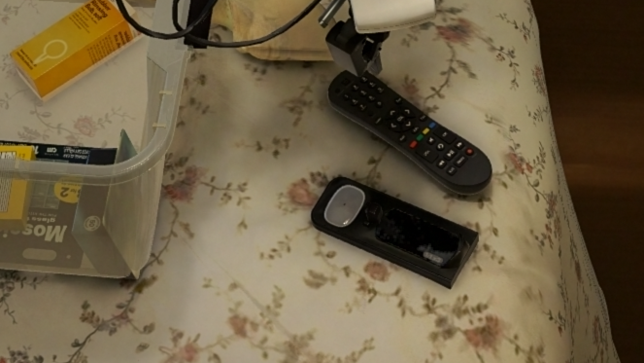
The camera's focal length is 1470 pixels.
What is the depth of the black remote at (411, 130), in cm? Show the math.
Real size ≈ 4.4 cm
Edge pixels: (398, 149), (424, 113)
Apparent size = √((424 − 398)² + (149 − 113)²) = 44 px
Distance = focal length × real size ÷ apparent size = 1470 × 4.4 ÷ 44 = 147.0 cm
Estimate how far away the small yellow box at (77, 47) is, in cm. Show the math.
Real size ≈ 5.6 cm
Edge pixels: (59, 20), (89, 66)
Apparent size = √((89 − 59)² + (66 − 20)²) = 55 px
Distance = focal length × real size ÷ apparent size = 1470 × 5.6 ÷ 55 = 149.7 cm
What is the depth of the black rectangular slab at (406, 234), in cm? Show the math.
Real size ≈ 15.2 cm
Edge pixels: (320, 196), (466, 261)
Apparent size = √((466 − 320)² + (261 − 196)²) = 160 px
Distance = focal length × real size ÷ apparent size = 1470 × 15.2 ÷ 160 = 139.7 cm
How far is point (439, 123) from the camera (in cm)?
143.7
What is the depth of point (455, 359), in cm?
128.9
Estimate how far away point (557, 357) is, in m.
1.332
